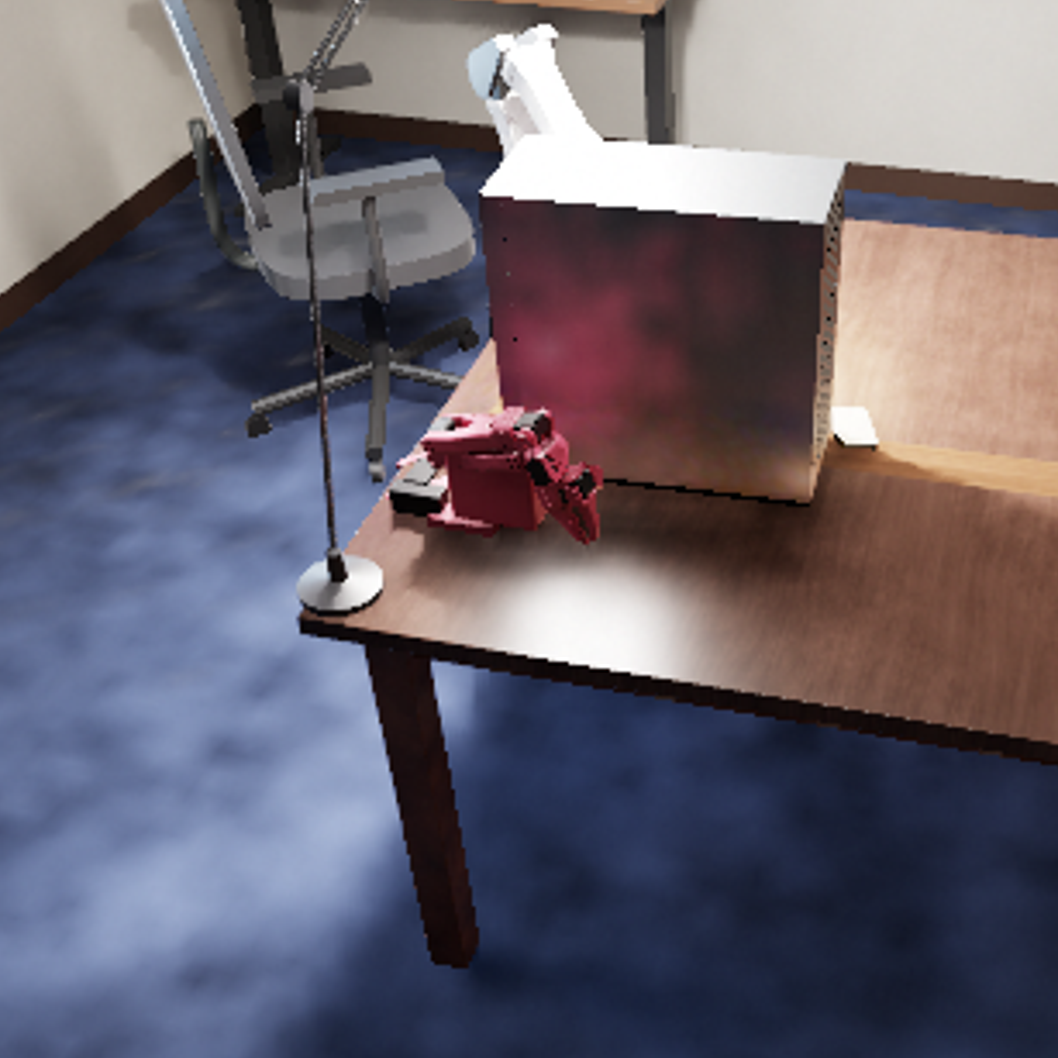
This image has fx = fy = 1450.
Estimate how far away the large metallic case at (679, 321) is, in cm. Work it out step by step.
Real size ≈ 42.9 cm
Edges: (489, 307), (836, 333)
Apparent size = √((836 − 489)² + (333 − 307)²) = 348 px
Distance = focal length × real size / apparent size = 1450 × 42.9 / 348 = 178.8 cm
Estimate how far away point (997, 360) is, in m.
2.146
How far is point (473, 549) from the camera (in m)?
1.832
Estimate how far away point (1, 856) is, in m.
2.437
